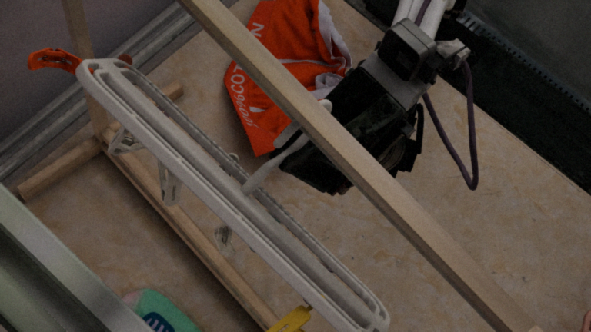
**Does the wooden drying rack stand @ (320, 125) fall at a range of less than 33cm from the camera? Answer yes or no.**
No

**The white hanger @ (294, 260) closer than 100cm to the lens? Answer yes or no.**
Yes

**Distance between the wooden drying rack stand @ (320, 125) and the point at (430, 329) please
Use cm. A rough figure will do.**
64cm

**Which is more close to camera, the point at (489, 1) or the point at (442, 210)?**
The point at (442, 210)

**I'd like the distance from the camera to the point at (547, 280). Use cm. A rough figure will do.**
136cm

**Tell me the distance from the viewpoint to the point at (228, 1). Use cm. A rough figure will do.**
157cm

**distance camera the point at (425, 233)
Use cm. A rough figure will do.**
72cm

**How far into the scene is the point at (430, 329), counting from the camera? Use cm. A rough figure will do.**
132cm

